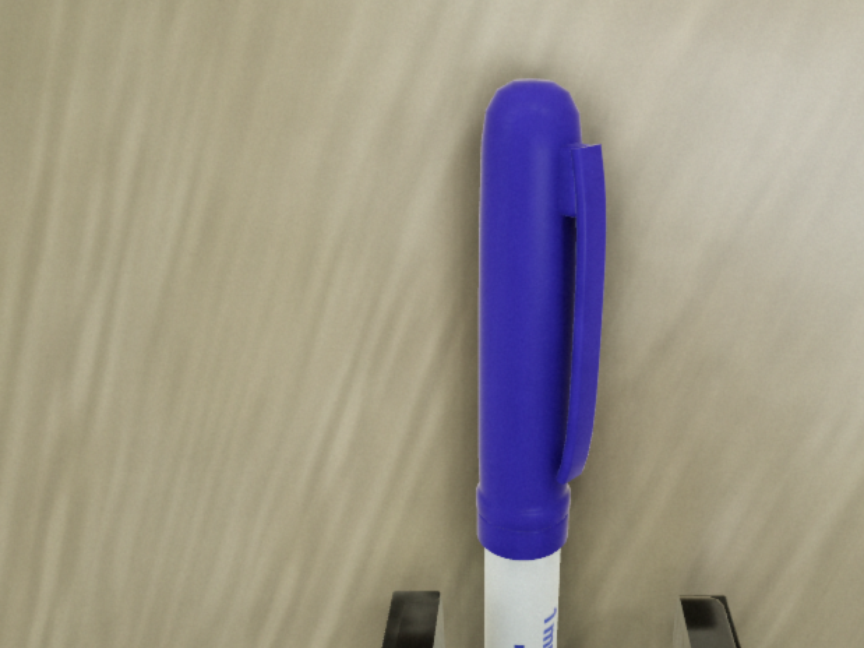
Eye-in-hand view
the surface at 137,303 distance to camera ... 12.3 centimetres.
the surface at 426,16 distance to camera ... 10.9 centimetres.
the surface at 137,303 side relative to gripper (left/right) ... Left.
lateral correction for the surface at 426,16 ... 1.6 centimetres to the left.
the surface at 137,303 up/down offset (gripper frame) ... 5.0 centimetres up.
the surface at 426,16 vert. offset from the gripper's centerline, wrist cam ... 8.6 centimetres up.
